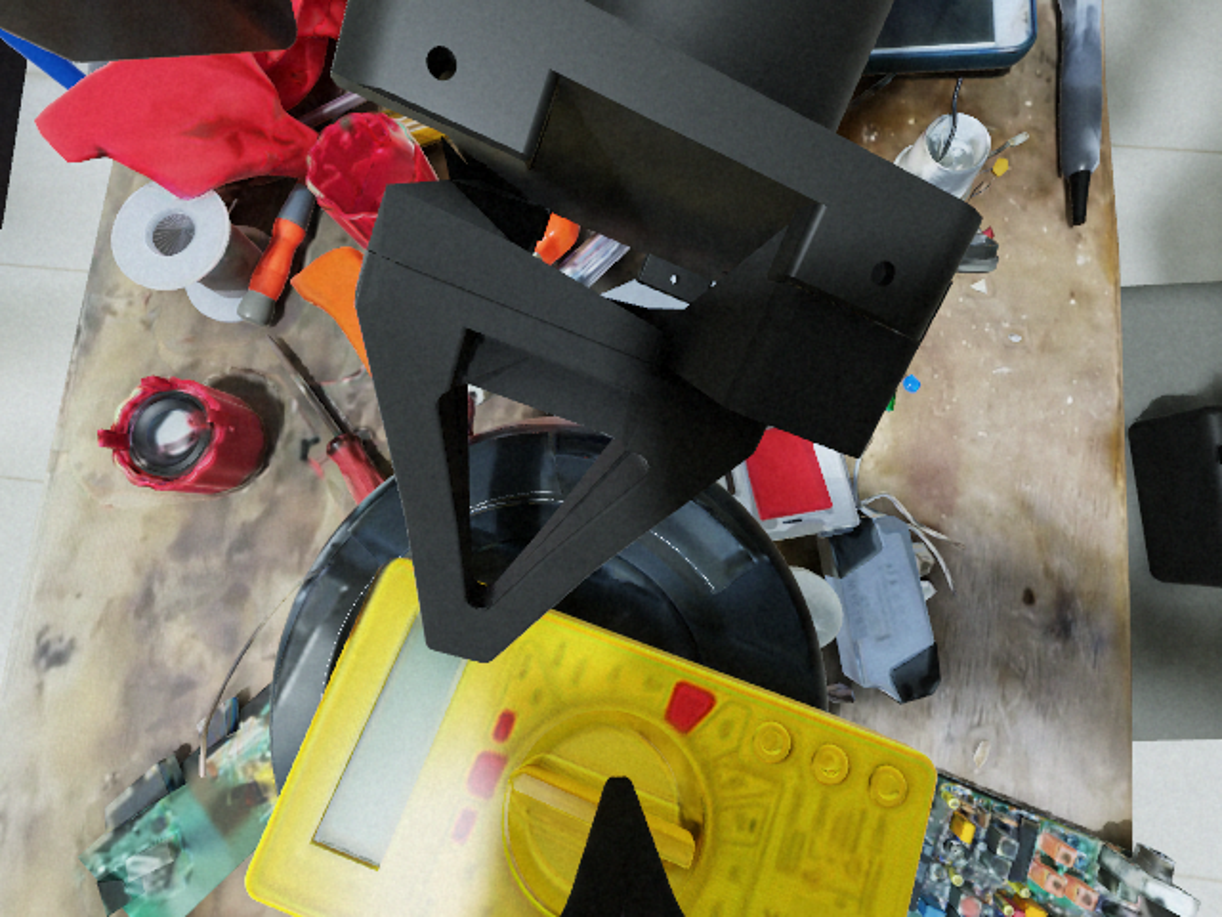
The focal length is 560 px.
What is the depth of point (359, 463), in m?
0.26
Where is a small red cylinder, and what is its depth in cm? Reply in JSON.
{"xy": [201, 419], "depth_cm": 24.3}
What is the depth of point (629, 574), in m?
0.15
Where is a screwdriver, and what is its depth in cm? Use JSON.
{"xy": [252, 304], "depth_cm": 27.3}
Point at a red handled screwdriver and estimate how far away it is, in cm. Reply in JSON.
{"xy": [369, 478], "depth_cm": 25.9}
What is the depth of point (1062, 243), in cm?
27.4
